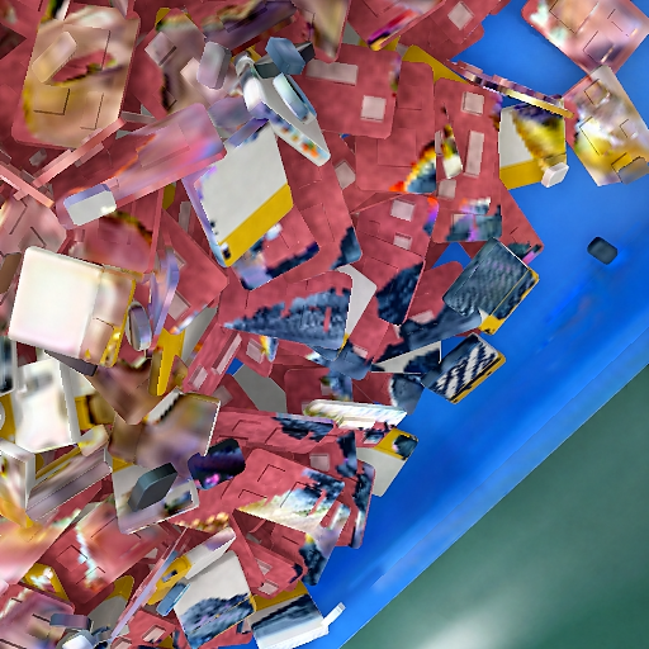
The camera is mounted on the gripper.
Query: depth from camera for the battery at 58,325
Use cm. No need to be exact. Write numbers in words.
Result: Thirteen centimetres
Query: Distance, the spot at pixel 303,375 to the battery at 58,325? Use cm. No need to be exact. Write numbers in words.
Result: Six centimetres
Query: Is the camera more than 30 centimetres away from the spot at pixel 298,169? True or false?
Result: False
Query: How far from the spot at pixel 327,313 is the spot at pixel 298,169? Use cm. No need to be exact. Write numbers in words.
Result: Three centimetres
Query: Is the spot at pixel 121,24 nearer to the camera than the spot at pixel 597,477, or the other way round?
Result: The spot at pixel 121,24
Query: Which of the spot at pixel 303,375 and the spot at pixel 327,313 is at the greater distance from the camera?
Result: The spot at pixel 303,375
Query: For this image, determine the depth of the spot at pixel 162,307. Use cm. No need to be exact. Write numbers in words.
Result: Twelve centimetres
